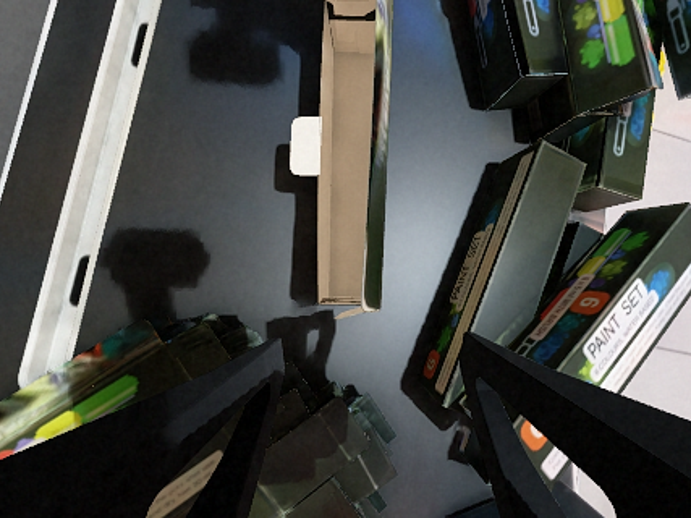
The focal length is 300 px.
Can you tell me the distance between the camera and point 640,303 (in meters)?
0.150

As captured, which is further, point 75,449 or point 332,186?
point 332,186

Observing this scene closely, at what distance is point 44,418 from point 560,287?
0.279m

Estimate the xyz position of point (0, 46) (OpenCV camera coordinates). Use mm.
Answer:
(-236, -147, 232)

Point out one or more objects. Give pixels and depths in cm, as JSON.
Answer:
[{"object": "open paint set box", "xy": [345, 86], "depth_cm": 21.0}]

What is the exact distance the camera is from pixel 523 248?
173mm

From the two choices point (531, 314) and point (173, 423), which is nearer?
point (173, 423)

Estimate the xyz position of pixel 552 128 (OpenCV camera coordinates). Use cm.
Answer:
(14.6, -9.1, 20.0)

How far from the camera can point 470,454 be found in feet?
0.649

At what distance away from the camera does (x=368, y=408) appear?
179 millimetres

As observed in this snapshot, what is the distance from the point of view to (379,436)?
173 mm

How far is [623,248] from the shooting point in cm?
16.6

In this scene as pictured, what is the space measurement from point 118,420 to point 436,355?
175 millimetres

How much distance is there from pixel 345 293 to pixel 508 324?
10.2cm

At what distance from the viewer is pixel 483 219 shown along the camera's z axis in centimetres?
20.9

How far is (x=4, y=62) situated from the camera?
23.7 centimetres

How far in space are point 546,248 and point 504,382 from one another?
141 millimetres

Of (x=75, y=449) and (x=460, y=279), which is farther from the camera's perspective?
(x=460, y=279)
